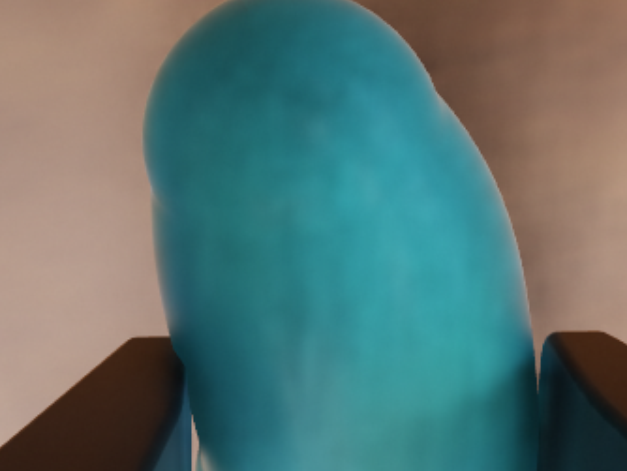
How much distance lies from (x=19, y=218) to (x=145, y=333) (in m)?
0.016

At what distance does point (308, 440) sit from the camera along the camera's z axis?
9.8 cm

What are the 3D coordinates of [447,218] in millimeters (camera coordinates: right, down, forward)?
(8, -1, 94)

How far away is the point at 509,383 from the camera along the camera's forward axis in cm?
10.3

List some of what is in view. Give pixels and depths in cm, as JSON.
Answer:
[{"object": "teal toy cucumber", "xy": [344, 151], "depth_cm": 9.0}]

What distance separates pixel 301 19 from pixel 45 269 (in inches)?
2.39

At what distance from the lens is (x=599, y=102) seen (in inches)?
5.11

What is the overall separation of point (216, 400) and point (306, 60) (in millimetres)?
24

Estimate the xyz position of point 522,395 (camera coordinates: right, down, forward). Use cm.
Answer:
(1.4, 1.1, 10.6)

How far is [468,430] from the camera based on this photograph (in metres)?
0.102

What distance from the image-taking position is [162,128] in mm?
93

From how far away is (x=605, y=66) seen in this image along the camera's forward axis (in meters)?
0.128

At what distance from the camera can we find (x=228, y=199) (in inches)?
3.60

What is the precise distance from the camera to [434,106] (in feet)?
0.309
